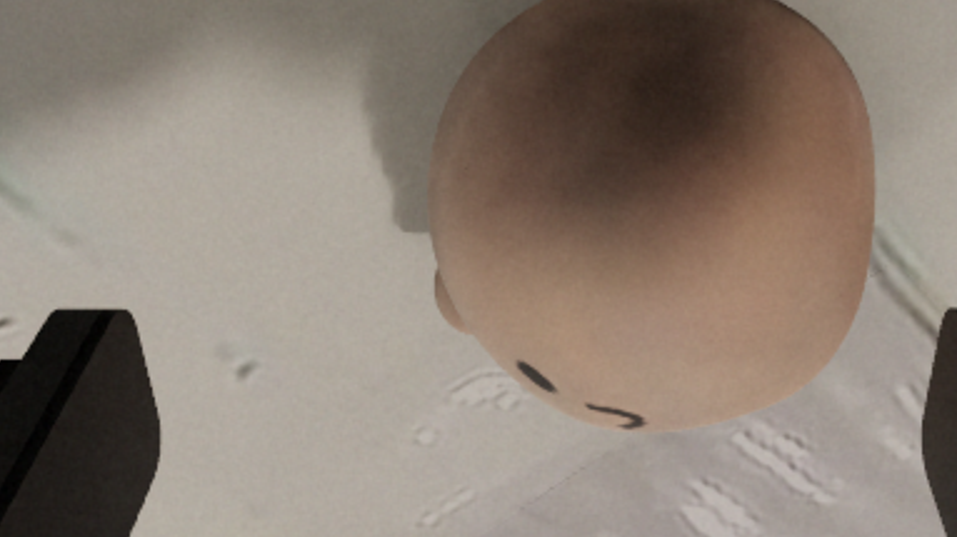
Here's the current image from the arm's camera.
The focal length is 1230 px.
* **gripper tip distance to the round toy:** 0.075 meters
* **lateral move to align with pixel column 153, row 36:** 0.090 meters to the left
* **remaining end effector advance to pixel column 565, row 385:** 0.068 meters
* **pixel column 153, row 36 forward separation from the gripper tips along the tool axis:** 0.142 meters
